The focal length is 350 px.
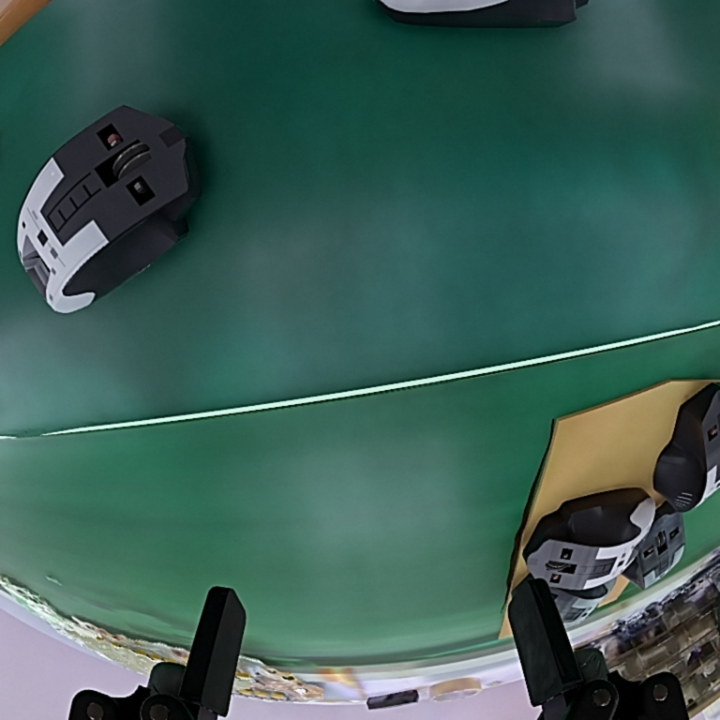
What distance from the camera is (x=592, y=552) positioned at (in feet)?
0.567

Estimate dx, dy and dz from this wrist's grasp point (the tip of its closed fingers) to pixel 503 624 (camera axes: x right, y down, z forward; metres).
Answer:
(0.148, 0.216, 0.184)

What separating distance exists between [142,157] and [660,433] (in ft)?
1.100

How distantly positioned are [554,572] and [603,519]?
0.168 ft

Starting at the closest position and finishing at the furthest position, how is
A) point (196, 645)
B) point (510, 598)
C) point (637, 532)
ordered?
point (196, 645) < point (637, 532) < point (510, 598)

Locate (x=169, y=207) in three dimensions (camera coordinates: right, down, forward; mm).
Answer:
(-79, -63, 123)

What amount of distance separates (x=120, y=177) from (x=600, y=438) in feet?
0.934

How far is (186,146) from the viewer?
0.113 meters

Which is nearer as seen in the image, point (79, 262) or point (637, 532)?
point (79, 262)

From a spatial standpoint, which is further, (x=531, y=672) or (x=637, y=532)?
(x=637, y=532)

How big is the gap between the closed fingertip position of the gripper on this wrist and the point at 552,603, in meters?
0.055

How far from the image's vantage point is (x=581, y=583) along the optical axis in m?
0.184

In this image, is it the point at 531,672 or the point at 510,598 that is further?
the point at 510,598

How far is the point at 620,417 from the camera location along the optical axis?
0.176 meters

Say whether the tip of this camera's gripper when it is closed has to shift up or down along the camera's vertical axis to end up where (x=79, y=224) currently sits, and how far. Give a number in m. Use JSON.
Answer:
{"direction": "up", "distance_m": 0.121}

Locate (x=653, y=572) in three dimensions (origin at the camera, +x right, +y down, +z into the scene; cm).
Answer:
(25.6, 18.5, 19.2)

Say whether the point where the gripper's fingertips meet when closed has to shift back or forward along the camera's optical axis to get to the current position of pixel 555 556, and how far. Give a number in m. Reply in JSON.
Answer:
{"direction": "forward", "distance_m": 0.089}

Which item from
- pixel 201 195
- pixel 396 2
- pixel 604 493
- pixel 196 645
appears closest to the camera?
pixel 196 645

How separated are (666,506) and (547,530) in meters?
0.139

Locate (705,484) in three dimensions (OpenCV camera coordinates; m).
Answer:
(0.233, 0.084, 0.146)

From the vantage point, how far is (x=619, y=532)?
17.1 centimetres

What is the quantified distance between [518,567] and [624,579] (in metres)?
0.198

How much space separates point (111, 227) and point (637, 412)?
0.293 metres

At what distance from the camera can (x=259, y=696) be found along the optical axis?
0.379 meters

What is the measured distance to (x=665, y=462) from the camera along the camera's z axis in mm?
185

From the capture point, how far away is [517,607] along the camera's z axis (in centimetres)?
8.4

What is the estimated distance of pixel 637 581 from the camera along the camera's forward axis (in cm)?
21.2
